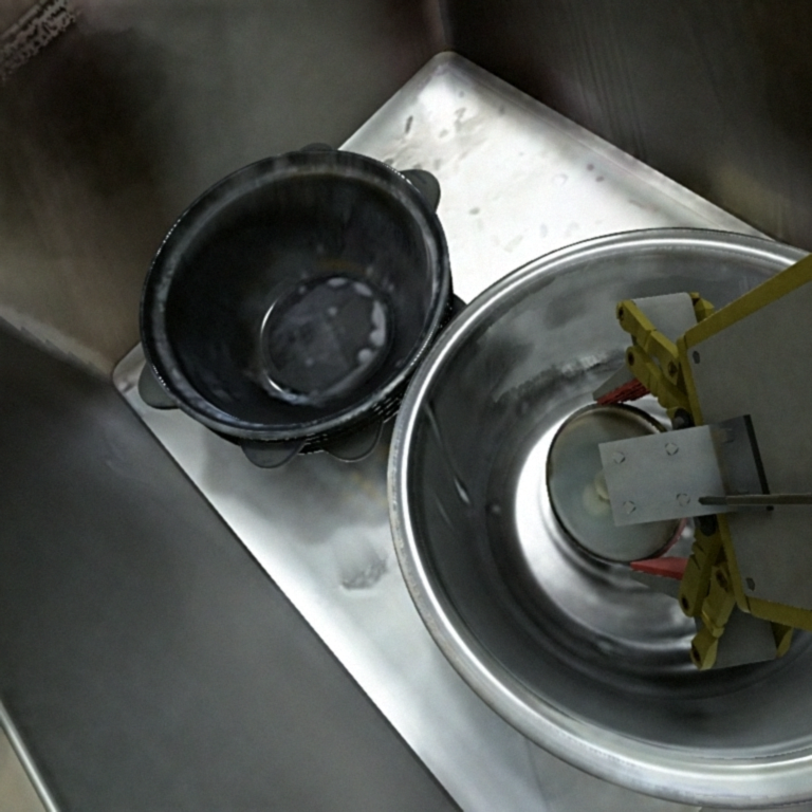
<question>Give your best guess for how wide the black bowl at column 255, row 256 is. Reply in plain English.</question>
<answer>Close to 19.6 cm.</answer>
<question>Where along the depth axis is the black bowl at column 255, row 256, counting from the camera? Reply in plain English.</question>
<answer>Its depth is about 43.5 cm.</answer>
